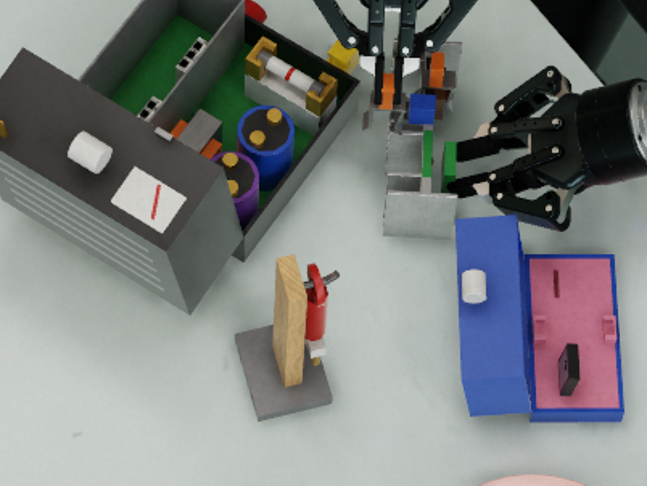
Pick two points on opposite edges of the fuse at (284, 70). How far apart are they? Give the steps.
Physical size ≈ 6.1 cm
Endpoints: (257, 55), (321, 92)
Size in pixels = √((321 - 257)² + (92 - 55)²) = 74 px
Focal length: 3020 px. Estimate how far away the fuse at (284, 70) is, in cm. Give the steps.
Depth = focal length × physical size / size in pixels = 3020 × 6.1 / 74 = 248.9 cm
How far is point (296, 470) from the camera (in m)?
2.330
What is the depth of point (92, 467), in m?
2.325
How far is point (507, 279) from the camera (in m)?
2.313
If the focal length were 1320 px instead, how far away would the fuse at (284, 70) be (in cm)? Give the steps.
Depth = focal length × physical size / size in pixels = 1320 × 6.1 / 74 = 108.8 cm
